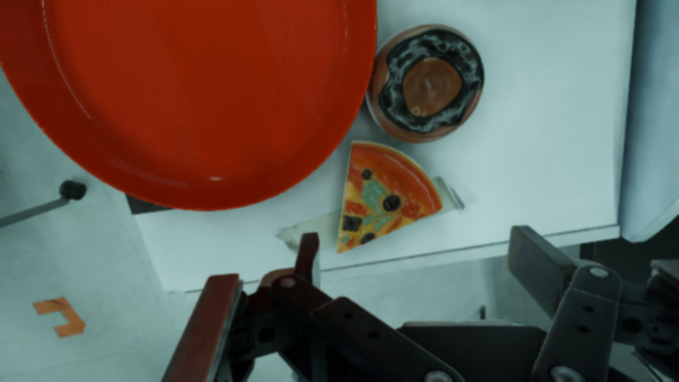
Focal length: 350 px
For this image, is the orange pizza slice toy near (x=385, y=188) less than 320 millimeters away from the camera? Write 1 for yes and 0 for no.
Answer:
1
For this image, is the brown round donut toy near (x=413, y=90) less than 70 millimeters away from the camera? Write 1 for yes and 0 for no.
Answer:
0
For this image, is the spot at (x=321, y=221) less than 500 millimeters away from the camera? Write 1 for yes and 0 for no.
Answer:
1
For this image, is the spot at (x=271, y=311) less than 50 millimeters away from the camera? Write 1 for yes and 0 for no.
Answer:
0
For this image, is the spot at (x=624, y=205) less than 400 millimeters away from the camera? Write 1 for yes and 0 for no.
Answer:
1
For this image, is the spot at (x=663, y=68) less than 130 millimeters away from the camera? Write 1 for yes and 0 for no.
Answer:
0
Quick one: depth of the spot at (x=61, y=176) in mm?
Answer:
The distance from the camera to the spot at (x=61, y=176) is 1056 millimeters.
